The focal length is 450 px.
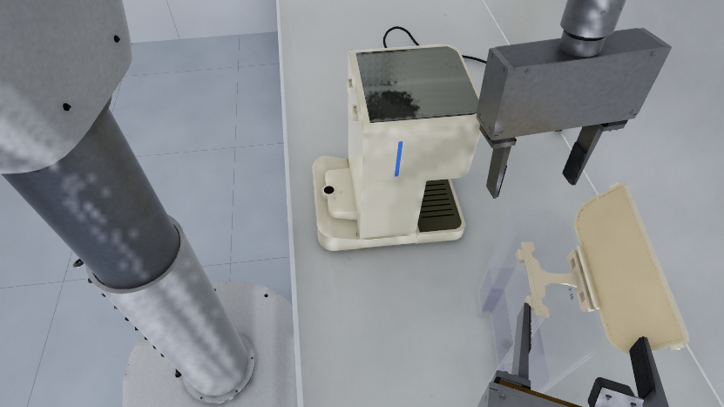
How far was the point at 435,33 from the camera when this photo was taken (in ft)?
3.995

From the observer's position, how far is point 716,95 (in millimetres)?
620

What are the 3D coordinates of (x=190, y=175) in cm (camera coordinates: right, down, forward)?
(-76.2, -12.4, 196.8)

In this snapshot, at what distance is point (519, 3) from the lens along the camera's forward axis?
1113mm

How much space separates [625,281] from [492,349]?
27.6 centimetres

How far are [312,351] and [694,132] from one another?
64.0 cm

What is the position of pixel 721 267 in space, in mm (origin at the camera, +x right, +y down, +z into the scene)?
(492, 88, 641)

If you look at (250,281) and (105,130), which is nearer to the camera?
(105,130)

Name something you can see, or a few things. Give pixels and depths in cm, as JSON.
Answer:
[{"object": "cream appliance", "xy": [421, 105], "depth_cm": 61.4}]

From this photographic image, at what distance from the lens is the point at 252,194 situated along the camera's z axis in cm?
191.1

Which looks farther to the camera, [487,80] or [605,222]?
[605,222]

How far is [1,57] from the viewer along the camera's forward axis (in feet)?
1.088

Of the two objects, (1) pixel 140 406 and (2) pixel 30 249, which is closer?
(1) pixel 140 406

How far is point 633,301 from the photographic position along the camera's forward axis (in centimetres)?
46.5

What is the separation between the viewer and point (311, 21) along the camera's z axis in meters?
1.247

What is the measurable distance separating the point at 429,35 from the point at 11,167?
1045 millimetres

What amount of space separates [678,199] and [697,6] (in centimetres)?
27.1

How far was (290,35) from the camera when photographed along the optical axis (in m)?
1.205
